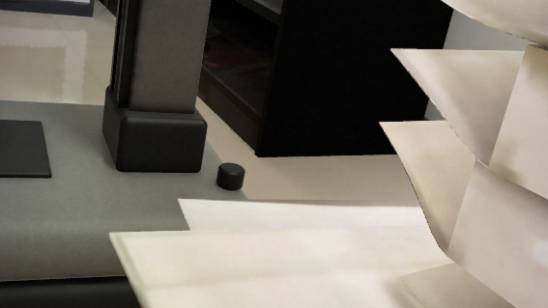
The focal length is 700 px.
Question: Going by depth from the camera, is the surface at (329, 182) the nearer one relative to the surface at (462, 182)?
Answer: no

Question: Does the surface at (106, 131) or the surface at (345, 183) sit farther from the camera?
Answer: the surface at (345, 183)

Question: The surface at (434, 279) — depth? Give it in metres.
Answer: 0.293 metres

Question: What's the range from the camera to the surface at (158, 164)? Give it in metres.
Answer: 1.030 metres

Question: Estimate the distance that separates the surface at (158, 164) and the surface at (329, 182). Give it in metres.
Answer: 0.665 metres

